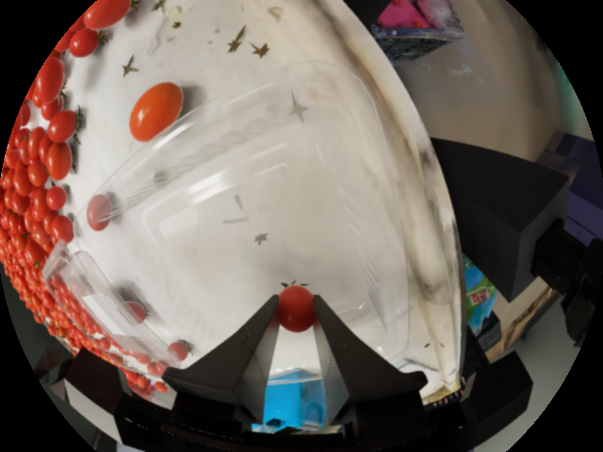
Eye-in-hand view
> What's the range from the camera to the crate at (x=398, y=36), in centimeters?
38
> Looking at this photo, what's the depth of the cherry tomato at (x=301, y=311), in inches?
4
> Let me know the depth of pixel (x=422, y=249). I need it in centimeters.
11
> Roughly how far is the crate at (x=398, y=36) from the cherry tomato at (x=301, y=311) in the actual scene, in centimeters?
71
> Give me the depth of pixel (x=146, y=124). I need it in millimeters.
73
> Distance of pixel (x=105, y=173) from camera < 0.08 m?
nope
